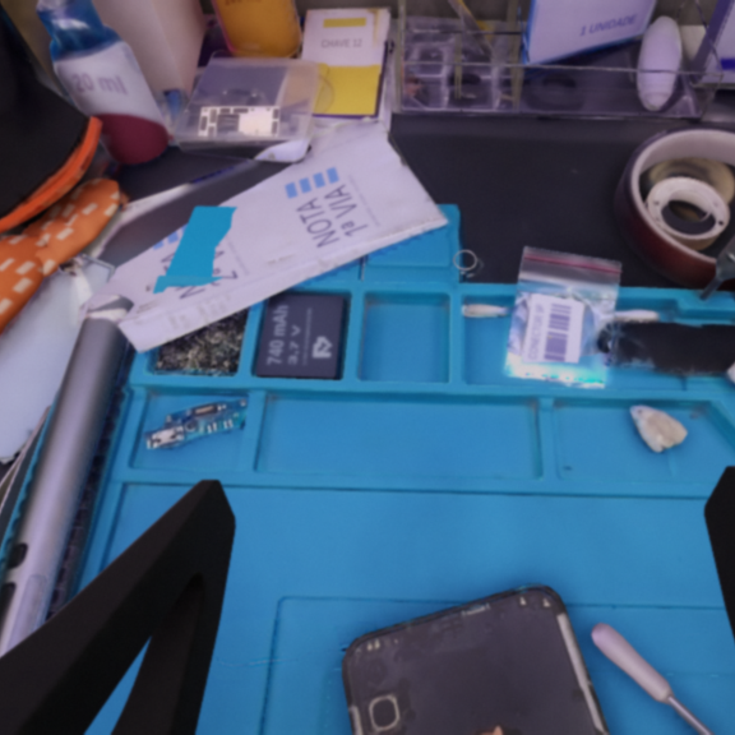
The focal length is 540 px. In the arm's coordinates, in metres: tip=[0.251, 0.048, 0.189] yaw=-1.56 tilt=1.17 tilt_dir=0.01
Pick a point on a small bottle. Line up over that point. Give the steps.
Small bottle: at (129, 101)
Where the gripper would land: (448, 558)
Error right in the picture ~ -0.144 m
Error up in the picture ~ 0.193 m
Picture right, in the arm's axes = (cos(yaw), sin(yaw)) = (cos(-1.56), sin(-1.56)) = (0.011, -1.000)
Picture up, in the arm's axes = (-sin(yaw), cos(yaw)) = (1.000, 0.011)
Move = error right * picture right + error up * picture up = -0.144 * (0.011, -1.000) + 0.193 * (1.000, 0.011) = (0.191, 0.146) m
Target = tip + move = (0.251, 0.048) + (0.191, 0.146) = (0.442, 0.194) m
Length of the move = sqrt(0.191**2 + 0.146**2) = 0.240 m
Lined up before the move (within 0.02 m)? 0.240 >= 0.02, so no
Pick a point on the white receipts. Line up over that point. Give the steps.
White receipts: at (296, 226)
Where the gripper would land: (448, 558)
Error right in the picture ~ -0.067 m
Error up in the picture ~ 0.140 m
Picture right, in the arm's axes = (cos(yaw), sin(yaw)) = (cos(-1.56), sin(-1.56)) = (0.011, -1.000)
Picture up, in the arm's axes = (-sin(yaw), cos(yaw)) = (1.000, 0.011)
Move = error right * picture right + error up * picture up = -0.067 * (0.011, -1.000) + 0.140 * (1.000, 0.011) = (0.139, 0.069) m
Target = tip + move = (0.251, 0.048) + (0.139, 0.069) = (0.390, 0.117) m
Length of the move = sqrt(0.139**2 + 0.069**2) = 0.155 m
Lined up before the move (within 0.02 m)? 0.155 >= 0.02, so no
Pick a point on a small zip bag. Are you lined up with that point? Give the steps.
Small zip bag: at (568, 286)
Where the gripper would land: (448, 558)
Error right in the picture ~ 0.050 m
Error up in the picture ~ 0.106 m
Picture right, in the arm's axes = (cos(yaw), sin(yaw)) = (cos(-1.56), sin(-1.56)) = (0.011, -1.000)
Picture up, in the arm's axes = (-sin(yaw), cos(yaw)) = (1.000, 0.011)
Move = error right * picture right + error up * picture up = 0.050 * (0.011, -1.000) + 0.106 * (1.000, 0.011) = (0.107, -0.049) m
Target = tip + move = (0.251, 0.048) + (0.107, -0.049) = (0.358, -0.001) m
Length of the move = sqrt(0.107**2 + (-0.049)**2) = 0.118 m
Lined up (within 0.02 m)? 0.118 >= 0.02, so no
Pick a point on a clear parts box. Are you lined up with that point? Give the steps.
Clear parts box: at (280, 92)
Where the gripper would land: (448, 558)
Error right in the picture ~ -0.086 m
Error up in the picture ~ 0.229 m
Picture right, in the arm's axes = (cos(yaw), sin(yaw)) = (cos(-1.56), sin(-1.56)) = (0.011, -1.000)
Picture up, in the arm's axes = (-sin(yaw), cos(yaw)) = (1.000, 0.011)
Move = error right * picture right + error up * picture up = -0.086 * (0.011, -1.000) + 0.229 * (1.000, 0.011) = (0.228, 0.089) m
Target = tip + move = (0.251, 0.048) + (0.228, 0.089) = (0.479, 0.137) m
Length of the move = sqrt(0.228**2 + 0.089**2) = 0.245 m
Lined up (within 0.02 m)? 0.245 >= 0.02, so no
